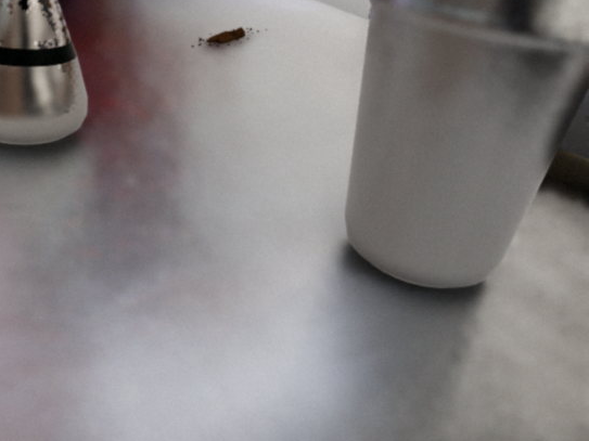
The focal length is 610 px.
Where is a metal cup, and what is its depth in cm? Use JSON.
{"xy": [437, 120], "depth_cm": 13.4}
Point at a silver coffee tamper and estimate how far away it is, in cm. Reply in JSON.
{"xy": [8, 78], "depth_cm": 19.0}
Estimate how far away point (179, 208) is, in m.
0.180
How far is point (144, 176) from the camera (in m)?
0.196
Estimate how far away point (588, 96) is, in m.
0.322
